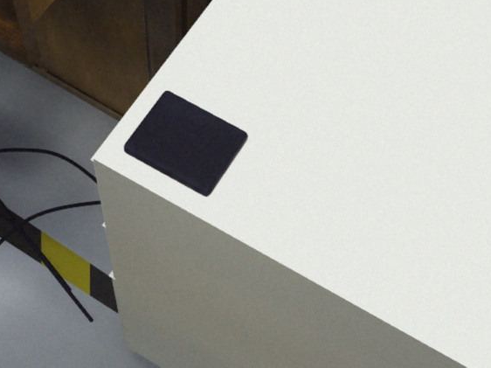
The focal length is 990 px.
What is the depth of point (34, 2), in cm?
74.3
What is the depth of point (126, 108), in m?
1.239
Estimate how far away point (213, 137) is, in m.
0.727
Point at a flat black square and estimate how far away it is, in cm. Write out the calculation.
Location: (179, 138)
Opposite edges: (143, 119), (229, 166)
Size in pixels = √((229 - 143)² + (166 - 119)²) = 98 px
Actual size ≈ 7.4 cm
Depth = focal length · actual size / size in pixels = 990 · 7.4 / 98 = 74.8 cm
